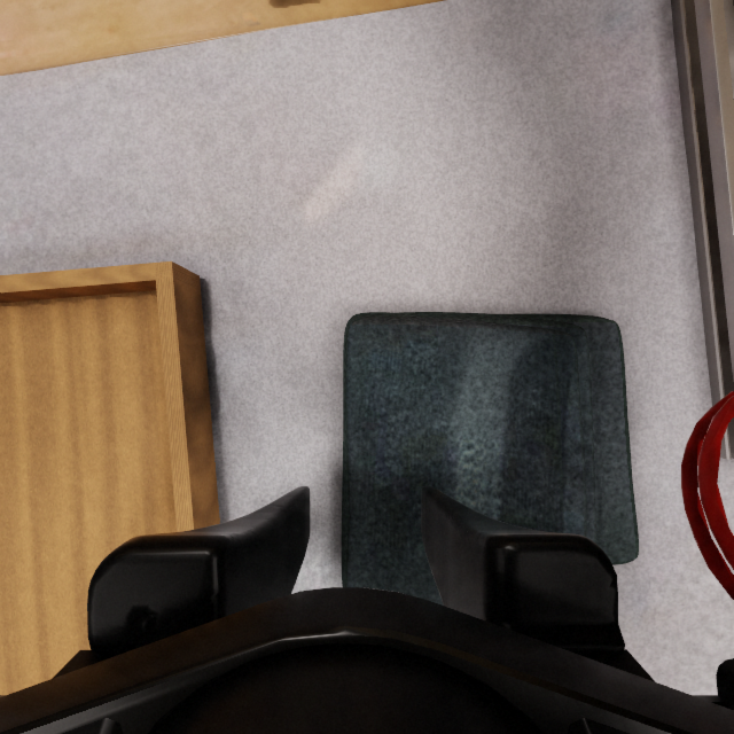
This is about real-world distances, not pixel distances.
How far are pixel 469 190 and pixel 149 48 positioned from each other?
0.20 m

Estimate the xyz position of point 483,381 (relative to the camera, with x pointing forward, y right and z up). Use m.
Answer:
(0.159, 0.056, -0.007)

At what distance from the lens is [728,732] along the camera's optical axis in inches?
1.57

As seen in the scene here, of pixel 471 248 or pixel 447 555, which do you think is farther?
pixel 471 248

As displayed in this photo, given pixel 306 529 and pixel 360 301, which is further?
pixel 360 301

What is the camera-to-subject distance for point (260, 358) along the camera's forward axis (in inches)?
7.03

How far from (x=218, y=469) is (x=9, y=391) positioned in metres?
0.11

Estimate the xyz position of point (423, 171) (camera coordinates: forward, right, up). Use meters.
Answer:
(0.177, 0.030, 0.105)

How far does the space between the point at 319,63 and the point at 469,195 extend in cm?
10.7

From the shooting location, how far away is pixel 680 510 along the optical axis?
0.583ft

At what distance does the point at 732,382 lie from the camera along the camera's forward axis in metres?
0.17

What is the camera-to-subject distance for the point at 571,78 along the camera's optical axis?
0.18m

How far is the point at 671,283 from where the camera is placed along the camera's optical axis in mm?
177

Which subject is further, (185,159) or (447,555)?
(185,159)

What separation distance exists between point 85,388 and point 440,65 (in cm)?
25.2

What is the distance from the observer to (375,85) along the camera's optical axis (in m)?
0.18

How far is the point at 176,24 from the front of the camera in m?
0.18

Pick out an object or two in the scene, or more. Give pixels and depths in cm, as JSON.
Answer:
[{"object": "wooden tray wall", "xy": [185, 426], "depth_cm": 15.2}]
